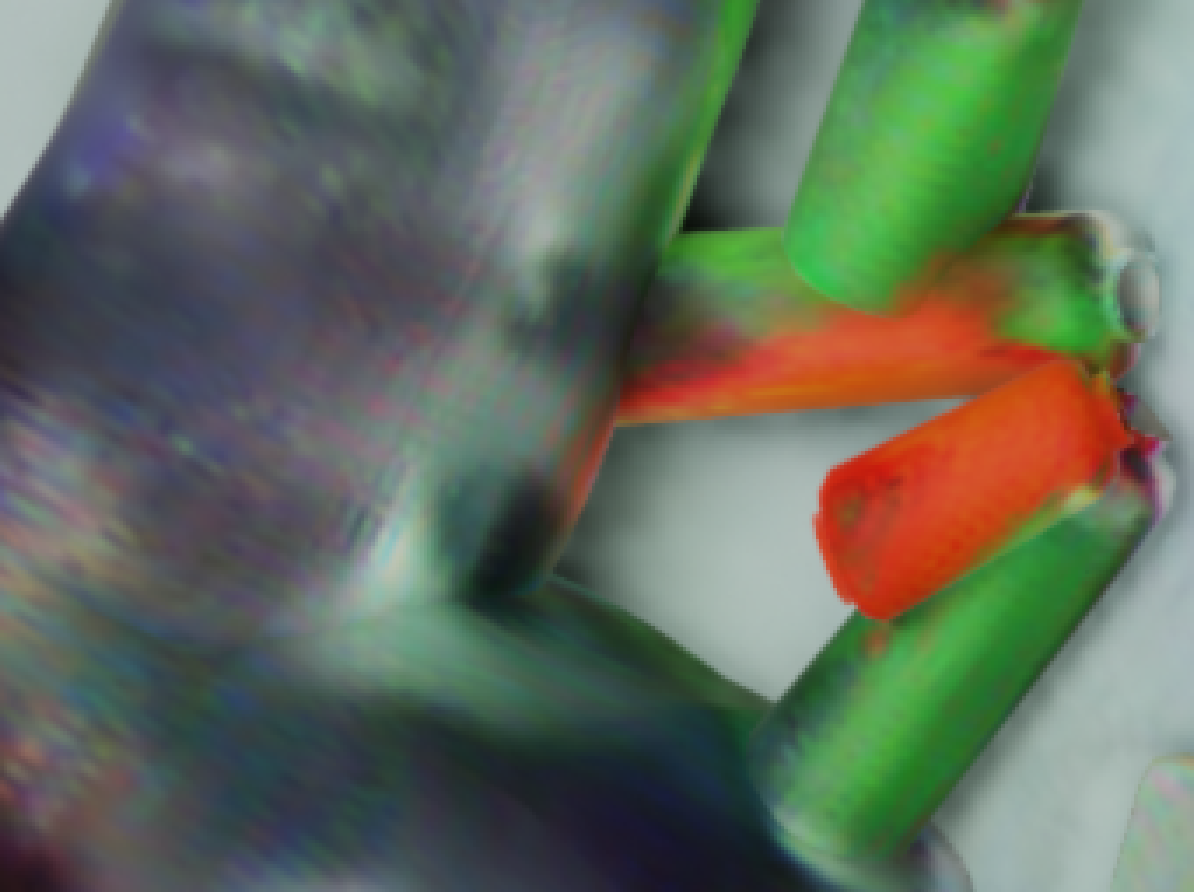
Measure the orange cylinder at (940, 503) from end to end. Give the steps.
True size ≈ 8.8 cm
Endpoints: (823, 562), (1123, 413)
Size in pixels = √((1123 − 823)² + (562 − 413)²) = 335 px
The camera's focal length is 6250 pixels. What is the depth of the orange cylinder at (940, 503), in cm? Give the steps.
Distance from the camera = focal length × true size ÷ size in pixels = 6250 × 8.8 ÷ 335 = 164.2 cm
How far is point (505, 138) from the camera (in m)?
1.692
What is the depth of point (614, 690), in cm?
169.0
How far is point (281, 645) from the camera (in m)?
1.716
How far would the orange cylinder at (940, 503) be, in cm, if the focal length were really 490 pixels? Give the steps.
Distance from the camera = focal length × true size ÷ size in pixels = 490 × 8.8 ÷ 335 = 12.9 cm
